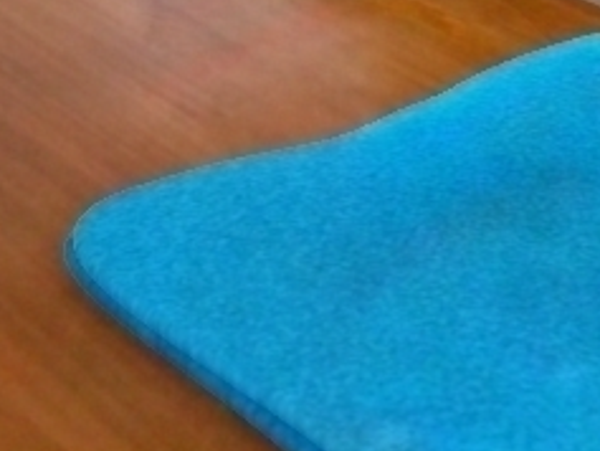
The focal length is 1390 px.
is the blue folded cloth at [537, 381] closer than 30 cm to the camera Yes
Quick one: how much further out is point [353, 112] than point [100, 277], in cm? I'd say 4.7 cm.
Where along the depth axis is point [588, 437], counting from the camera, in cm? 17.2 cm or so.
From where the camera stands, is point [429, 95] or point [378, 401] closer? Point [378, 401].
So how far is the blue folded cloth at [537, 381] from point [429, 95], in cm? approx 8.8 cm
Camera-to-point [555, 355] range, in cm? I'd estimate 18.4 cm.
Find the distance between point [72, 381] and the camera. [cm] Somewhere near 19.6 cm.
